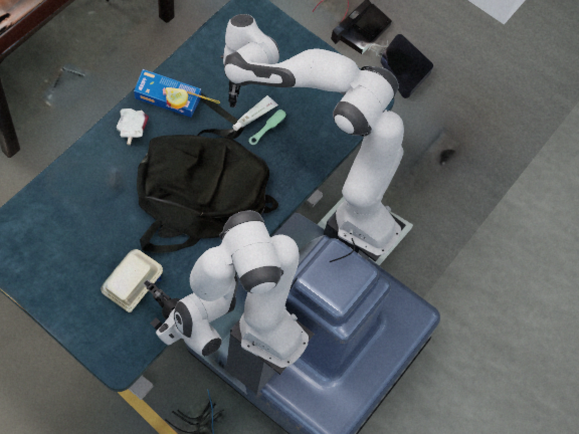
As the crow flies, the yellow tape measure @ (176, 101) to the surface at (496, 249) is 1.56 meters.
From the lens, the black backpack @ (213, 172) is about 3.43 meters away.
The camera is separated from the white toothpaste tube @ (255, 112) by 3.57 meters.
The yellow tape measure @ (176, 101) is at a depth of 3.49 meters.
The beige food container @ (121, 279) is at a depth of 3.22 meters.
